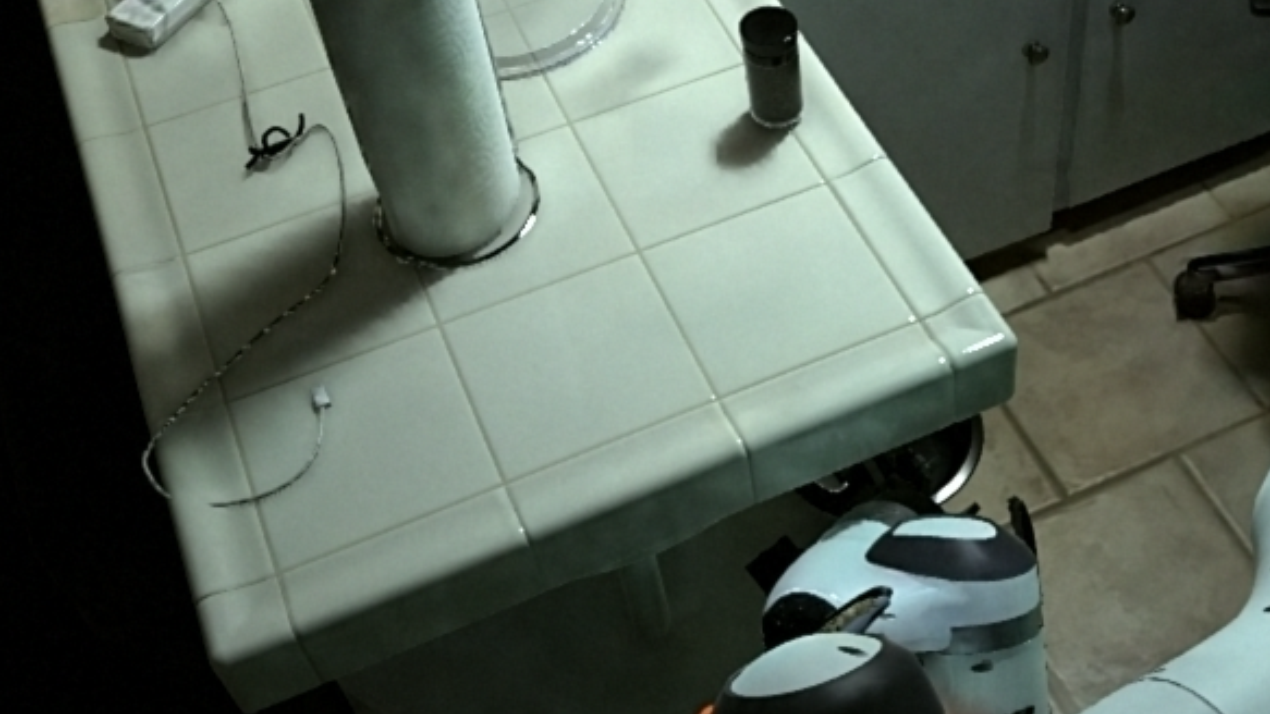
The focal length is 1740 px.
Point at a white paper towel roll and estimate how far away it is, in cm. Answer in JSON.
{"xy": [401, 90], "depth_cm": 115.8}
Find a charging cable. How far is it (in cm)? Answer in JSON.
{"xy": [275, 151], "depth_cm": 135.6}
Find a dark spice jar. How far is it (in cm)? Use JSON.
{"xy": [787, 96], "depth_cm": 133.2}
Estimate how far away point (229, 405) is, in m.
1.210
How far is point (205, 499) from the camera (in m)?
1.156
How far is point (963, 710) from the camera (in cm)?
111.5
